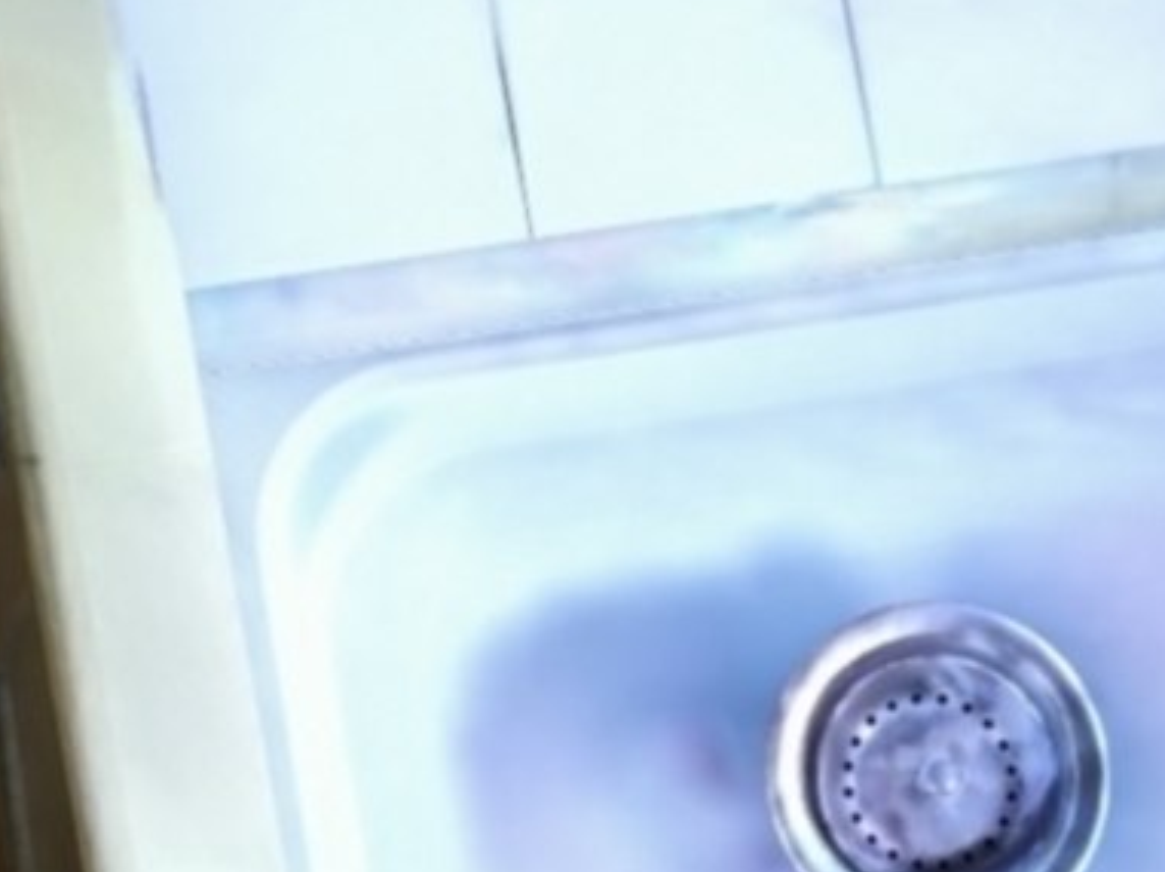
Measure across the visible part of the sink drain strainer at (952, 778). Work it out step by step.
Actual size ≈ 8.0 cm
Opposite edges: (817, 778), (1061, 778)
Apparent size = 1061 - 817 = 244 px
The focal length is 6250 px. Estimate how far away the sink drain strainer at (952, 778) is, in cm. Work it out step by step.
Depth = focal length * actual size / apparent size = 6250 * 8.0 / 244 = 204.9 cm
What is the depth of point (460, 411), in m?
1.937
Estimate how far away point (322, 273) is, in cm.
186.2
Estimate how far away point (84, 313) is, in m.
1.850
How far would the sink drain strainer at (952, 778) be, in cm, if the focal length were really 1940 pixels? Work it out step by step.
Depth = focal length * actual size / apparent size = 1940 * 8.0 / 244 = 63.6 cm
